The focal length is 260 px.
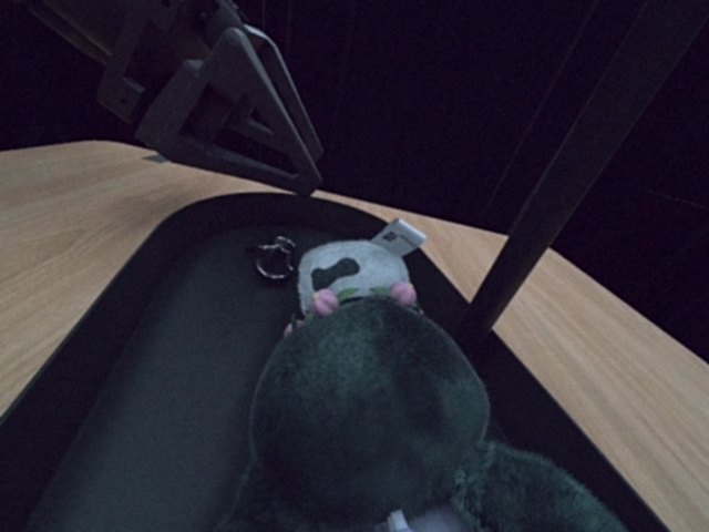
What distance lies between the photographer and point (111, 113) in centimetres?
128.7

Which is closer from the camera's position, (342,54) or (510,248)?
(510,248)

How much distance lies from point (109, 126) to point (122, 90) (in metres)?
1.80

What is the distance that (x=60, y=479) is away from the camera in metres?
0.07

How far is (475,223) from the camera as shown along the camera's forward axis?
4.006 feet

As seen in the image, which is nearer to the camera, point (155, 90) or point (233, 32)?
point (233, 32)

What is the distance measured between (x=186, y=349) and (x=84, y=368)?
3.1 centimetres

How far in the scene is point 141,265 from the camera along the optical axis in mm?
112

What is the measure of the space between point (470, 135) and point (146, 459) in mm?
1245

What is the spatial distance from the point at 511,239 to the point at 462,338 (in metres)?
0.05

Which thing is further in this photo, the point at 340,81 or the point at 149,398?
the point at 340,81

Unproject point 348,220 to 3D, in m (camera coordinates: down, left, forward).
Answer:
(-0.040, 0.005, 0.220)

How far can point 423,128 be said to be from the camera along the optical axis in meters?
1.04

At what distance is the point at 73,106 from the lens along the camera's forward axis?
4.194 ft

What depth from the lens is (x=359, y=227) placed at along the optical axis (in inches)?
8.61

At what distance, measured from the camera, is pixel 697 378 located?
0.592 feet

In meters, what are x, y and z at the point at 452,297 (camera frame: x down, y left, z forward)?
(0.018, -0.054, 0.142)
